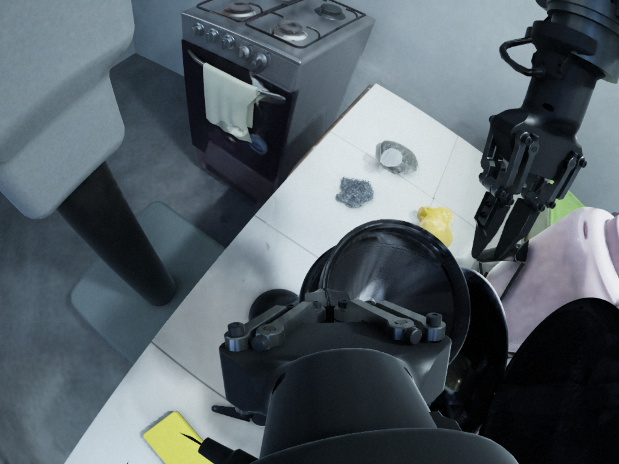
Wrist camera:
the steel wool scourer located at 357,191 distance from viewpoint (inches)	26.2
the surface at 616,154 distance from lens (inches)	31.9
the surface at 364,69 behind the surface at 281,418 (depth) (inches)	47.0
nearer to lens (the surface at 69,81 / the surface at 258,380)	surface at 258,380
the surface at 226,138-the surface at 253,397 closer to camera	surface at 253,397
